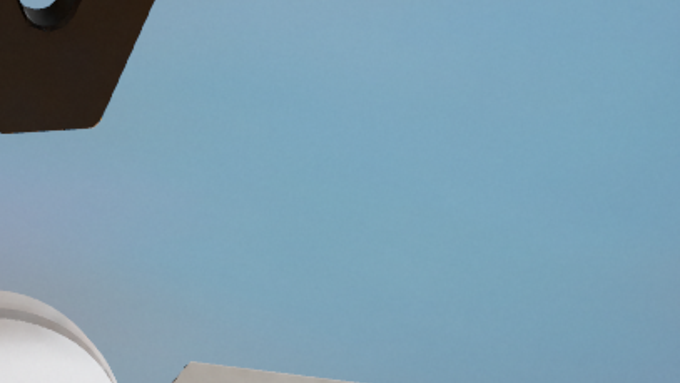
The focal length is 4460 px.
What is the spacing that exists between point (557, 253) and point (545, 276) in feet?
0.040

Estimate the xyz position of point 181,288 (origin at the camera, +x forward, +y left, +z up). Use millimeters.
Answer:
(737, 26, -16)

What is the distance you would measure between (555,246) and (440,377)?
0.067m

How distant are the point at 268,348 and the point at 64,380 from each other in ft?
0.425

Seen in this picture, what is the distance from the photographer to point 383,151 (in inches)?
31.89

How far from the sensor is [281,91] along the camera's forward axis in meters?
0.842

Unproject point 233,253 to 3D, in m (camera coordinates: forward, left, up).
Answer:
(0.755, 0.018, -0.010)

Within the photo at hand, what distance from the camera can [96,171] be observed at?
79.3cm

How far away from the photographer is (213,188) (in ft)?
2.580

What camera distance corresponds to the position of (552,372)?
27.88 inches

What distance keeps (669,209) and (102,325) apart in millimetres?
118

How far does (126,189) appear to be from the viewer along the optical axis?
30.85 inches

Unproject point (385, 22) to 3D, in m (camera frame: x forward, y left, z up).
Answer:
(0.887, -0.009, 0.034)

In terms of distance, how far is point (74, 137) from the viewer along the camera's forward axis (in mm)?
810

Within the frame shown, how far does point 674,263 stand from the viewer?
759 millimetres

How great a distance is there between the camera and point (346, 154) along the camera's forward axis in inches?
31.78
